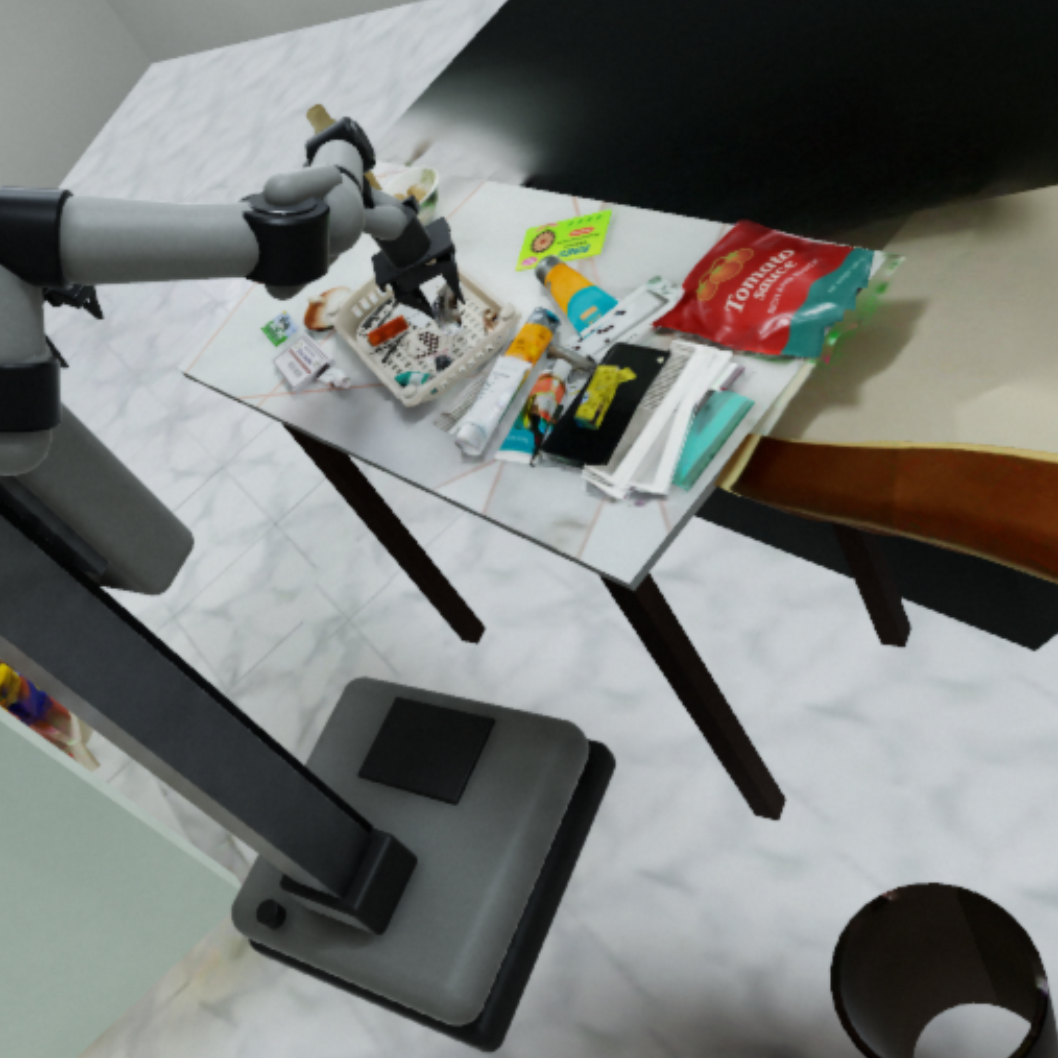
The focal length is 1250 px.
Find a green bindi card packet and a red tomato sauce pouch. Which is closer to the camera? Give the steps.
Green bindi card packet: pixel (572, 243), depth ≈ 159.2 cm
Red tomato sauce pouch: pixel (791, 301), depth ≈ 132.2 cm
Comparison: 132.2 < 159.2
Closer: red tomato sauce pouch
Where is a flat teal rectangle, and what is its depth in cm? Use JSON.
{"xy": [695, 455], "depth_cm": 128.1}
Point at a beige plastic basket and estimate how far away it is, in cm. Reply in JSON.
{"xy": [478, 299], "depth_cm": 162.2}
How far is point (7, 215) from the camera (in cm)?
109.0
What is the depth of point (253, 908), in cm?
195.8
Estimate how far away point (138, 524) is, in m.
1.39
